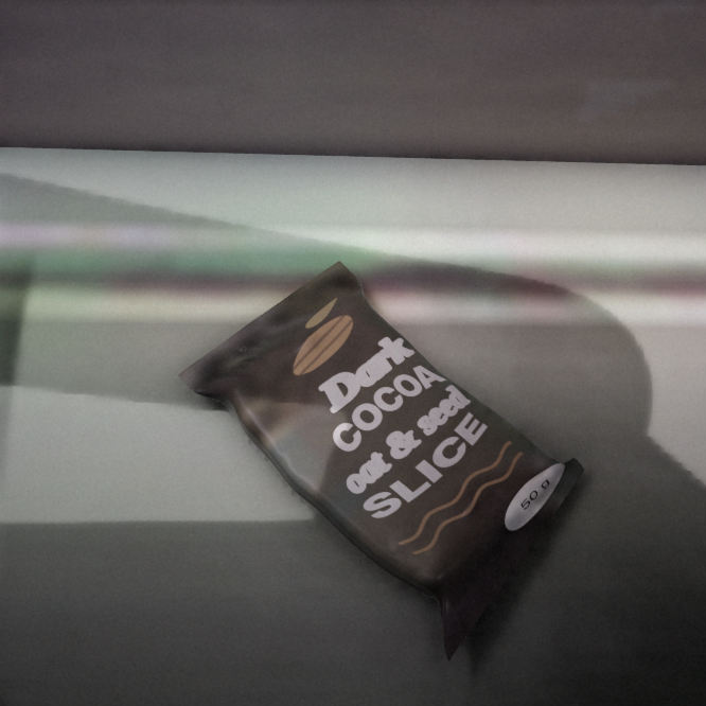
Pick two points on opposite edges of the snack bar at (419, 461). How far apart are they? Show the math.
Actual span ≈ 12.2 cm
Edges: (272, 307), (518, 566)
Apparent span = √((518 - 272)² + (566 - 307)²) = 357 px
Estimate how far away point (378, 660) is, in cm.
21.3
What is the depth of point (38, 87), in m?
0.281
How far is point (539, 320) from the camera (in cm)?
27.8
